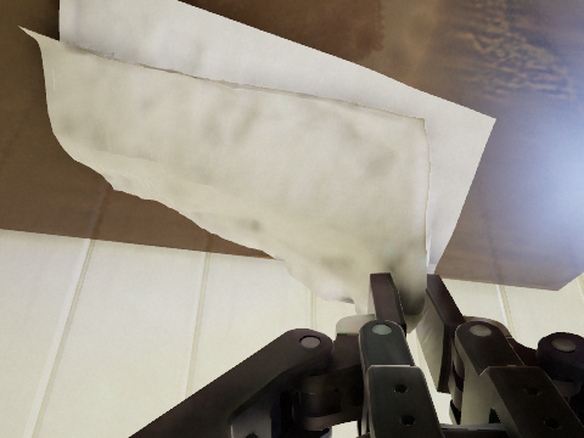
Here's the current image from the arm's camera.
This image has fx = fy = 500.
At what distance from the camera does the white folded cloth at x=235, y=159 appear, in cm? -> 18.3 centimeters
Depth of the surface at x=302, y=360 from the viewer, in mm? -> 111 millimeters
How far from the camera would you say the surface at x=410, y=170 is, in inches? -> 6.2 inches
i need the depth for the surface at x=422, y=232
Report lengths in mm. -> 157 millimeters
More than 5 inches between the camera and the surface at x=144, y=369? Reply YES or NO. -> YES
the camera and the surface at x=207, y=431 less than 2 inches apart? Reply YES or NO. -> NO
